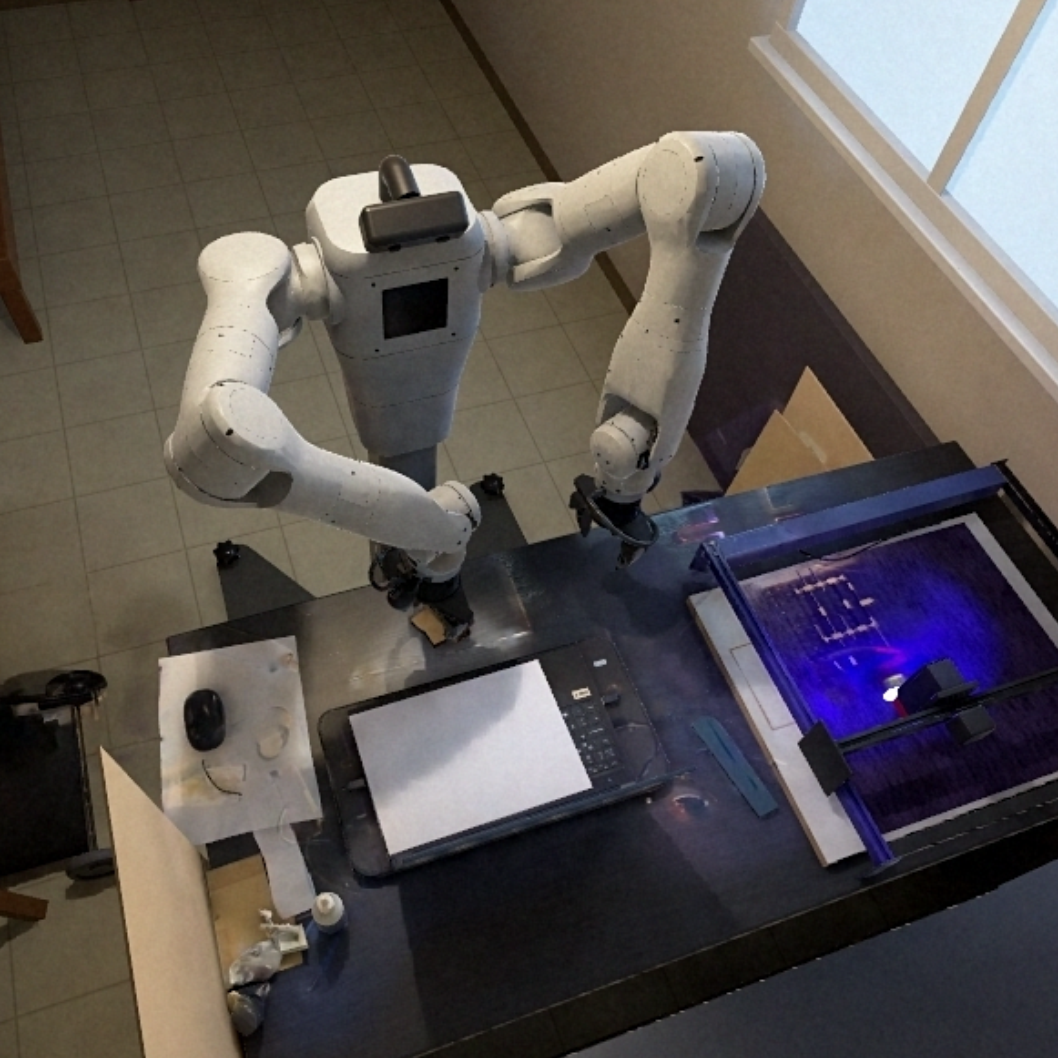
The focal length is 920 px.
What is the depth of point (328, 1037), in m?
1.150
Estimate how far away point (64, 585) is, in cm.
233.7
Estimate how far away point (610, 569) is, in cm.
153.3
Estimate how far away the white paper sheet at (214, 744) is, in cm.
130.3
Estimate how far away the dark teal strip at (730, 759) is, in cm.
129.7
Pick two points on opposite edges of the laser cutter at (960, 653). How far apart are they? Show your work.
Real span ≈ 54.7 cm
Endpoints: (900, 489), (1020, 813)
Span in the image = √((1020 − 900)² + (813 − 489)²) = 346 px
